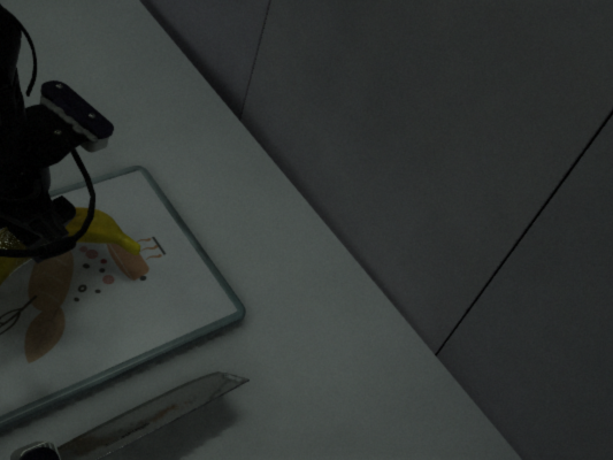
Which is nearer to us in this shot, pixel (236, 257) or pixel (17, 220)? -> Pixel (17, 220)
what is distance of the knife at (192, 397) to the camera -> Roughly 26.4 inches
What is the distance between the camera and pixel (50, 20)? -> Roughly 39.6 inches
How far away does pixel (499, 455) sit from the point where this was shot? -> Roughly 29.7 inches
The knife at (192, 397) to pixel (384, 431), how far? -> Roughly 7.6 inches
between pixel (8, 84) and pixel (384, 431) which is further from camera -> Pixel (384, 431)
